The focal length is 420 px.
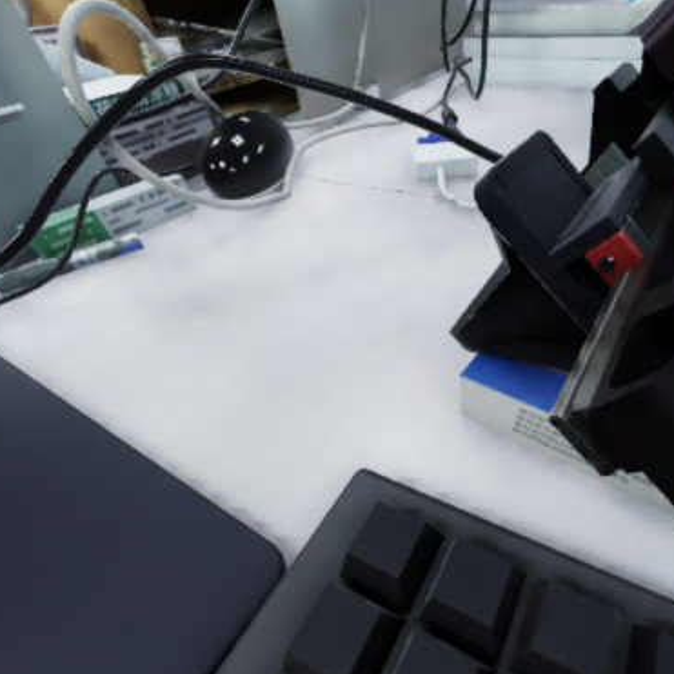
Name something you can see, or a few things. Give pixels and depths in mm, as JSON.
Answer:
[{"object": "black mouse", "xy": [253, 162], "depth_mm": 322}, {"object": "black cable", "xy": [386, 108], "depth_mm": 222}]

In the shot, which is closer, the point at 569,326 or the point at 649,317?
the point at 649,317

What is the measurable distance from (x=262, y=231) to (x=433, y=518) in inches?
9.04

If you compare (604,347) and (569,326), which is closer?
(604,347)

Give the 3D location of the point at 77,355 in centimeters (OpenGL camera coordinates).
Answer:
(-10.6, -0.9, -22.5)

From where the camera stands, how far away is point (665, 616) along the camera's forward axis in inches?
2.76

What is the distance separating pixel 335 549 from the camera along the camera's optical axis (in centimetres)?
10.3

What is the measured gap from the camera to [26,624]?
124 millimetres

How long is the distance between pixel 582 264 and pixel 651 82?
0.048 metres

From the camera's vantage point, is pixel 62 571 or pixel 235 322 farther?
pixel 235 322

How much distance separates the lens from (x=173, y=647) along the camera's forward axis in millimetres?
108

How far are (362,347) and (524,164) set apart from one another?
120 millimetres

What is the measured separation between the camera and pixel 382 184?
0.318m

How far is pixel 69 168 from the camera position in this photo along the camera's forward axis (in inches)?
9.34

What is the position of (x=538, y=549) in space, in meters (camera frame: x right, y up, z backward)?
(0.048, -0.049, -0.087)

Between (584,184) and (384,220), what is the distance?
200 mm

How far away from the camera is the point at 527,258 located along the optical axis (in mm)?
68

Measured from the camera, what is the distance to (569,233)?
0.063 m
